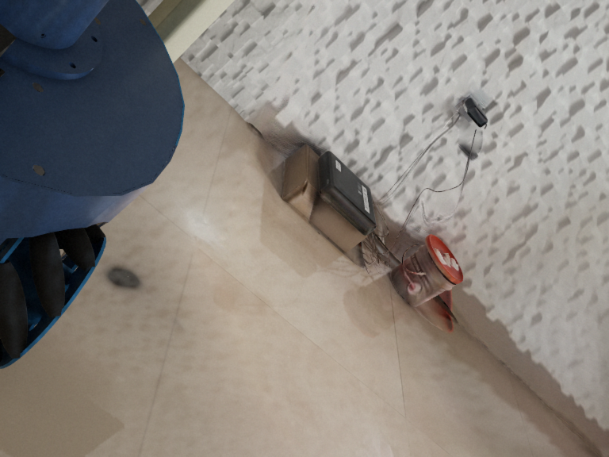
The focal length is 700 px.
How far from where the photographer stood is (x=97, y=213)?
722 millimetres

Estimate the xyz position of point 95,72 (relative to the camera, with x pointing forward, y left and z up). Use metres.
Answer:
(0.819, 0.244, 0.182)

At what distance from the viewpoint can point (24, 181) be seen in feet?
2.024

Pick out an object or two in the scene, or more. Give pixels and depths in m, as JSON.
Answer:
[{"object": "container", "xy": [457, 276], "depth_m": 1.941}, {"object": "black electronic box", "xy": [347, 198], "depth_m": 1.700}, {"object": "black power adapter", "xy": [476, 116], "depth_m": 1.742}, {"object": "tub", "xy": [419, 273], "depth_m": 1.876}]

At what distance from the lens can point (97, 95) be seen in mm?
794

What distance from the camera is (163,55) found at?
98.9cm

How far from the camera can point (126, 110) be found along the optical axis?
823 millimetres

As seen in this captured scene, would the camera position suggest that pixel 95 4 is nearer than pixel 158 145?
Yes

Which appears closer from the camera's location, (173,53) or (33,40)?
(33,40)

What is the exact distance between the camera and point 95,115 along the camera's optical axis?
30.16 inches

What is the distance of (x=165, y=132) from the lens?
865 millimetres

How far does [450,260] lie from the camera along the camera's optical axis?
1.979 metres

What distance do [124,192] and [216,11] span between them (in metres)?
0.511

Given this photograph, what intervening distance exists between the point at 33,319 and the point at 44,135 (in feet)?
0.685

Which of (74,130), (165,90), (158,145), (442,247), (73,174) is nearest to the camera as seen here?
(73,174)

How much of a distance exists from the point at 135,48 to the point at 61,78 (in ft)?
0.668

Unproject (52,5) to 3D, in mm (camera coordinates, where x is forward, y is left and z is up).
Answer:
(705, 253, 225)

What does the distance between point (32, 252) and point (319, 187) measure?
41.91 inches
